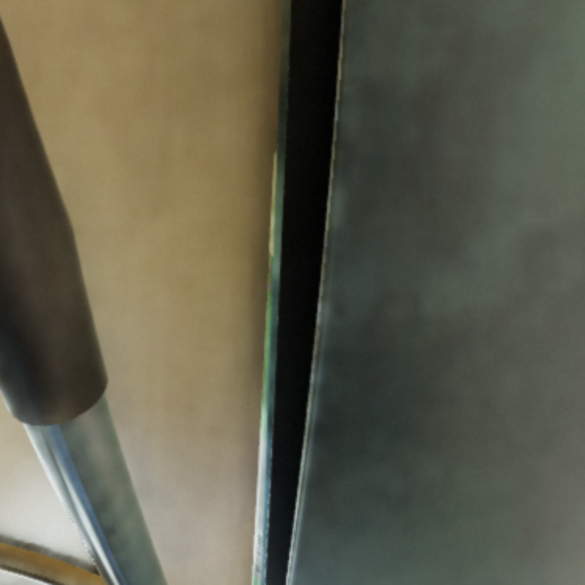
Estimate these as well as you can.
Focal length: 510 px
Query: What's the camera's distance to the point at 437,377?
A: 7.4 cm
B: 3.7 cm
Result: A: 7.4 cm
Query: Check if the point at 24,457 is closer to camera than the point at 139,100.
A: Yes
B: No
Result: B: No
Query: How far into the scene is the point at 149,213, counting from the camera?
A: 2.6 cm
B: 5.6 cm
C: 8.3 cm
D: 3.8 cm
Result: C: 8.3 cm
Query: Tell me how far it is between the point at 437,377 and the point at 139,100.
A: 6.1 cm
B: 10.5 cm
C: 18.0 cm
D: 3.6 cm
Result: A: 6.1 cm
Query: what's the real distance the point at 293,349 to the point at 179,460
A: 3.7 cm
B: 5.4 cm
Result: B: 5.4 cm
